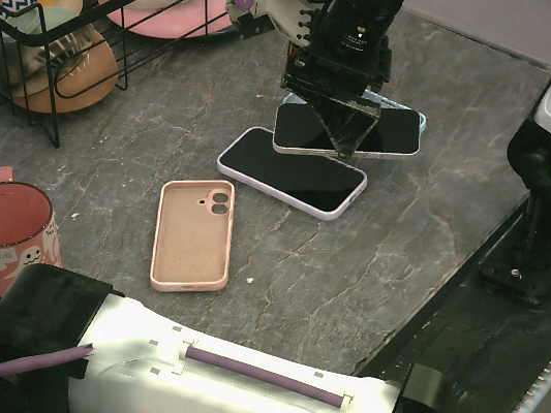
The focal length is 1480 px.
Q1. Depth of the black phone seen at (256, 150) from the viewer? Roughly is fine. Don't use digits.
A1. one hundred fifty-seven centimetres

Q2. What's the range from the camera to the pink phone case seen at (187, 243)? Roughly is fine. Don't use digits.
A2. one hundred forty-seven centimetres

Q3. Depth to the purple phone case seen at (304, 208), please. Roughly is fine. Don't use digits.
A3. one hundred fifty centimetres

